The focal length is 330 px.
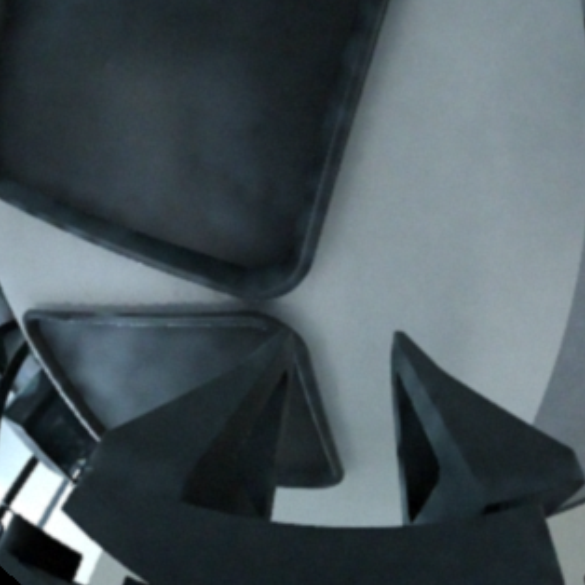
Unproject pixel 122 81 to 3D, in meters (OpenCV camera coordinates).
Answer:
(-0.142, -0.154, 0.200)

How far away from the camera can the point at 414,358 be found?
0.084m

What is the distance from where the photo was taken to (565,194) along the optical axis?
185mm

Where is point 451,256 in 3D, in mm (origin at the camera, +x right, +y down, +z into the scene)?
(120, -25, 230)

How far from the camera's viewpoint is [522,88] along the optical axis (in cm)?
15.4

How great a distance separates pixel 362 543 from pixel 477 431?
29 millimetres

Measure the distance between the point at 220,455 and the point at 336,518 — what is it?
623 mm

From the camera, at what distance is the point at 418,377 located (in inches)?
2.90

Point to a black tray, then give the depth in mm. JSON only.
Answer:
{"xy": [224, 77], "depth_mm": 189}

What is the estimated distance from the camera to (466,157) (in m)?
0.190

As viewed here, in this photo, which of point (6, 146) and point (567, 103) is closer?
point (567, 103)

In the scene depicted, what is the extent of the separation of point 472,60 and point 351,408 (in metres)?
0.334

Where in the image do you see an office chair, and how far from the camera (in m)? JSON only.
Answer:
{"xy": [2, 358], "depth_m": 0.752}

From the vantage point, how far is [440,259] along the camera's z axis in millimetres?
233

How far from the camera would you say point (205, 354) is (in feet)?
1.067

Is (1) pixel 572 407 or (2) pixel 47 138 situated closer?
(2) pixel 47 138

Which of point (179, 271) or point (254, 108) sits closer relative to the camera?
point (254, 108)

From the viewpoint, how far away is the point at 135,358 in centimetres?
35.7

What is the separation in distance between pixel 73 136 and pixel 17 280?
25.7 centimetres
